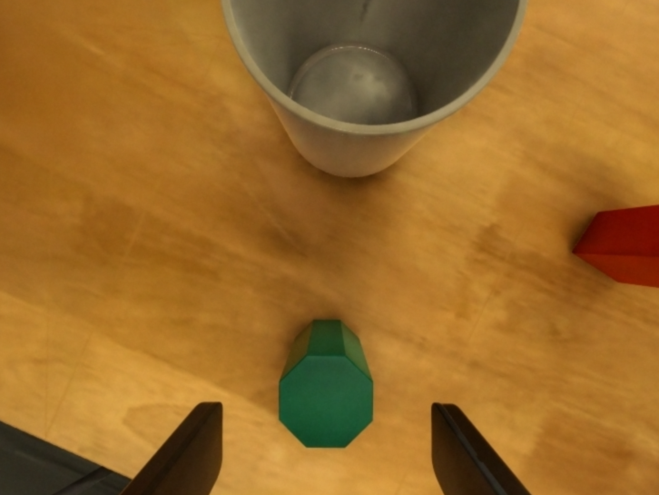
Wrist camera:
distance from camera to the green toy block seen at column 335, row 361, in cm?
7.9 cm.
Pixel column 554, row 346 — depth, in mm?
118 mm.
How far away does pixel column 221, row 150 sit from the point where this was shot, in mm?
115 mm.
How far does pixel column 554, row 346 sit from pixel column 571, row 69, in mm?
159 mm.
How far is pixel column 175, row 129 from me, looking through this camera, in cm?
11.5 cm.
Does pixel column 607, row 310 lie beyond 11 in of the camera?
Nope.
